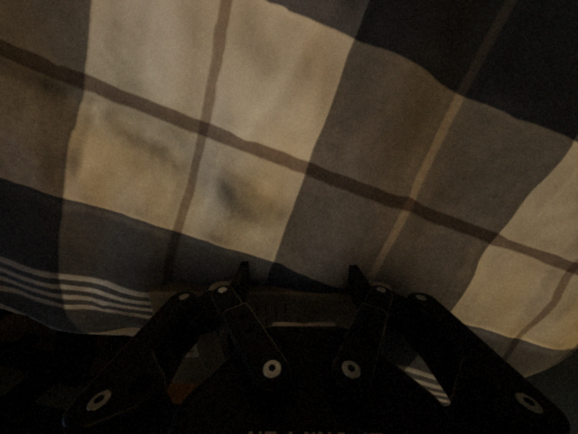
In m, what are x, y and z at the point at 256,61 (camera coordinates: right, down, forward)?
(-0.020, -0.092, 0.113)

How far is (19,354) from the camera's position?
85.8cm

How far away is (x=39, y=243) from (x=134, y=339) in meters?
0.132

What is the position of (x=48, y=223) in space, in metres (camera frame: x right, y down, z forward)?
(-0.165, 0.005, 0.132)

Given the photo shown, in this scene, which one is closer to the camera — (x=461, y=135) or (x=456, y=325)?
(x=456, y=325)

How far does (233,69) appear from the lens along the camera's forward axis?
0.380 feet

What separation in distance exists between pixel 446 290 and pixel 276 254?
0.137 meters

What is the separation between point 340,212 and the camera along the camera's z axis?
0.135 meters

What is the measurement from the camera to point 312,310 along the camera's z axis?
0.151 meters

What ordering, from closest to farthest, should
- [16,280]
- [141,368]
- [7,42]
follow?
1. [141,368]
2. [7,42]
3. [16,280]

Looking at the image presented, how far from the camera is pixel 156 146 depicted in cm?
13.0

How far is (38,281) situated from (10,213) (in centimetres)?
5.3

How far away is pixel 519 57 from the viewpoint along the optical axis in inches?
4.42

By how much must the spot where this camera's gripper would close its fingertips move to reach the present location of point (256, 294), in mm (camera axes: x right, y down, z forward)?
(-32, 17, -16)

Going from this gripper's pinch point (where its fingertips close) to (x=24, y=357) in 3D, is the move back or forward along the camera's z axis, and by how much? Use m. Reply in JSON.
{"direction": "forward", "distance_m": 0.695}

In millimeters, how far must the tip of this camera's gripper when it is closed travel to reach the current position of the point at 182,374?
147

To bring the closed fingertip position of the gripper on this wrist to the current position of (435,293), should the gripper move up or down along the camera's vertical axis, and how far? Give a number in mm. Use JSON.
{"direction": "down", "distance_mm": 19}

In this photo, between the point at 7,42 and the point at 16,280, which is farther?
the point at 16,280

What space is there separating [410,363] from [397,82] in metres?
0.226

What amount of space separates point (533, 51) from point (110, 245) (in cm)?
29.9

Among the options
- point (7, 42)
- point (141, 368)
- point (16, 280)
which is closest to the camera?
point (141, 368)

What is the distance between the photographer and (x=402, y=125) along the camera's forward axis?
11.7cm

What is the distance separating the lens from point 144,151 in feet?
0.425

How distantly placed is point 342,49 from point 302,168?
0.069 metres

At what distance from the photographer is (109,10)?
110 mm

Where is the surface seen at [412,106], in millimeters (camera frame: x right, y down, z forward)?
(74, -66, 115)

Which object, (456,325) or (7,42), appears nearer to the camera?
(456,325)
